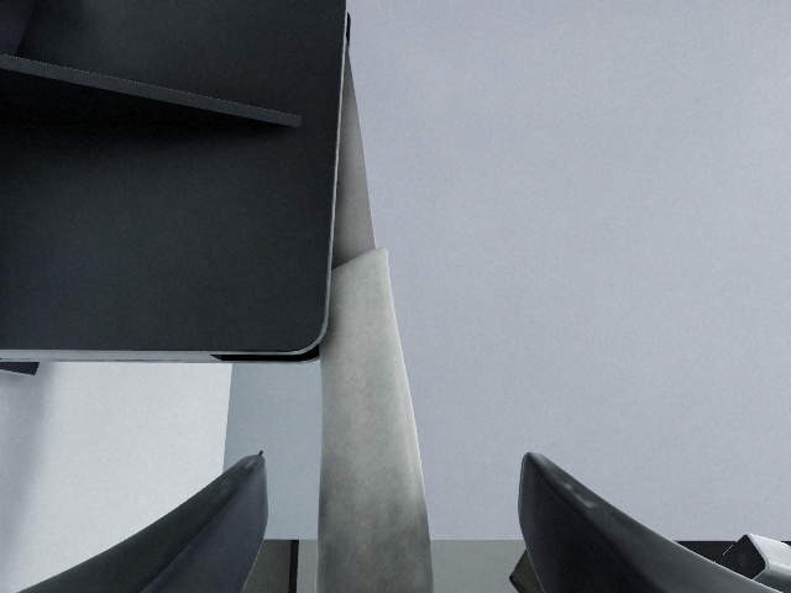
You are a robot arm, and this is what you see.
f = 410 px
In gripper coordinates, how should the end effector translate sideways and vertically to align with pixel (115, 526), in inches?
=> Move 5.7 in to the left and 3.3 in down.
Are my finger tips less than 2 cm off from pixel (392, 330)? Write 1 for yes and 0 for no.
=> 0
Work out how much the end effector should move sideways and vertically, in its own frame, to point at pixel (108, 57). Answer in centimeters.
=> The in-plane displacement from the gripper axis to pixel (108, 57) amounts to 10.2 cm to the left and 13.1 cm up.
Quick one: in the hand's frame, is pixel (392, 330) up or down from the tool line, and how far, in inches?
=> Move 1.6 in up.
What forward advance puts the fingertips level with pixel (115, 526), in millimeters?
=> 87 mm or so.
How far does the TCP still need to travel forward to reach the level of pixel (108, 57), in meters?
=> Roughly 0.057 m.
